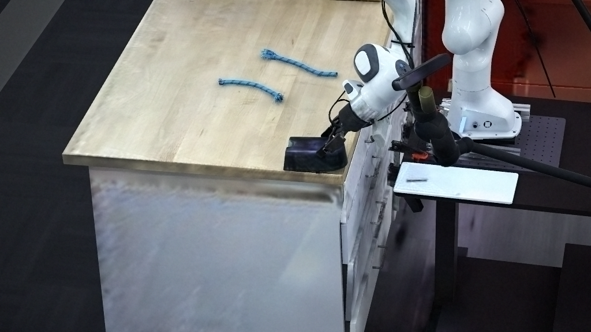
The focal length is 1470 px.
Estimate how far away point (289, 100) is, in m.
4.377
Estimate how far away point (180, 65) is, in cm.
458.5
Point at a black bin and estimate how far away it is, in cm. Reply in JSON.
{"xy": [305, 151], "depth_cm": 402.4}
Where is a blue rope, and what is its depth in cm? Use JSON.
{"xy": [287, 60], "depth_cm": 455.6}
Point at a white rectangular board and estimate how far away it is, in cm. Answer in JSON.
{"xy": [423, 180], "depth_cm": 422.1}
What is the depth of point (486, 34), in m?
4.132
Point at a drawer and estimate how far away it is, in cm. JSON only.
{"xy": [351, 185], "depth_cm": 421.6}
